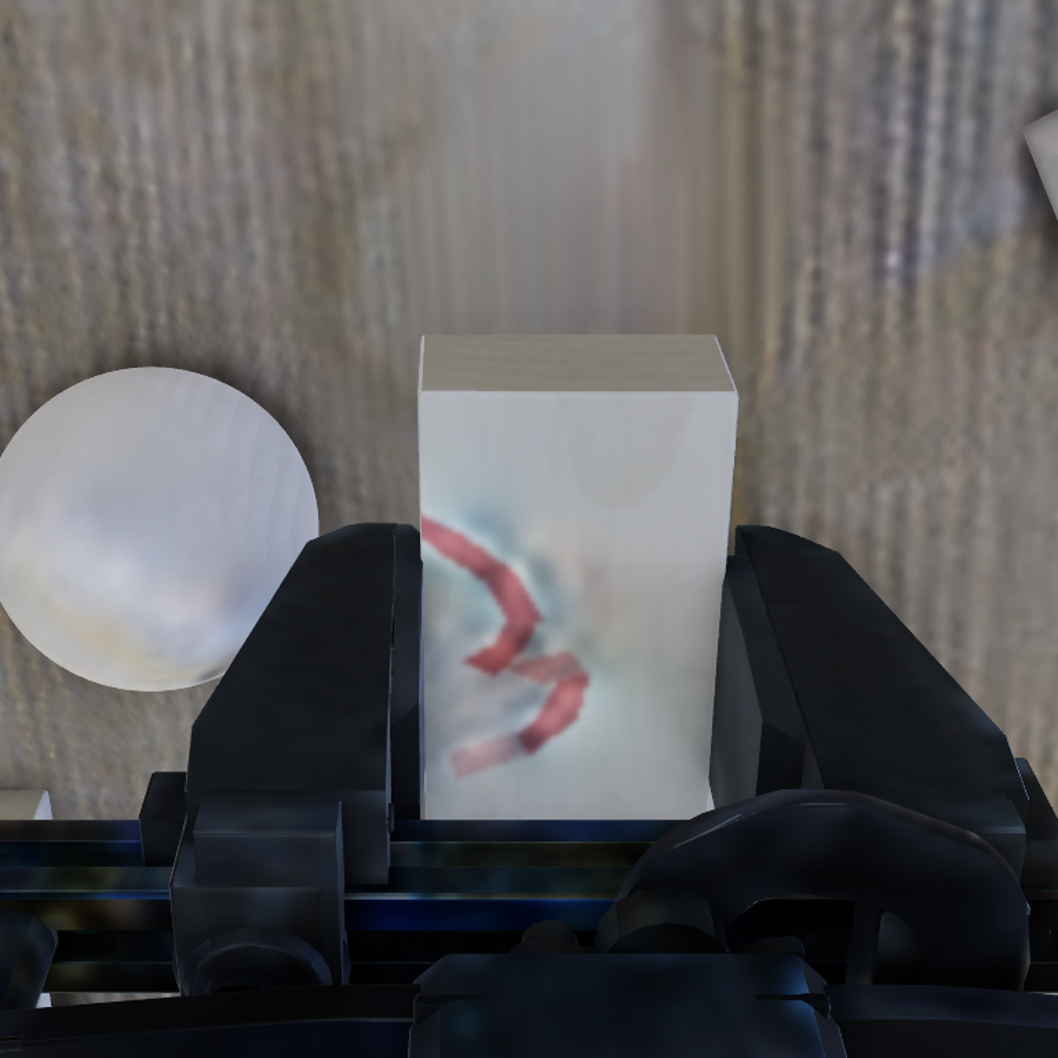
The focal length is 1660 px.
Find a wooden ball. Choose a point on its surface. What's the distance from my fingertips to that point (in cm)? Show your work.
Where the fingertips would meet: pixel (565, 633), depth ≈ 17.1 cm
Wooden ball: pixel (117, 539), depth ≈ 19.5 cm
Ahead = object depth - fingertip depth = 19.5 - 17.1 = 2.4 cm
Right of the fingertips ≈ -5.1 cm
Down from the fingertips ≈ -1.0 cm
Straight-line distance = √(ahead² + right² + down²) = √(2.4² + (-5.1)² + (-1.0)²) = 5.7 cm
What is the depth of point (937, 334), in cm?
22.5
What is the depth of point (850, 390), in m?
0.229
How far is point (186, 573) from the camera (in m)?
0.197
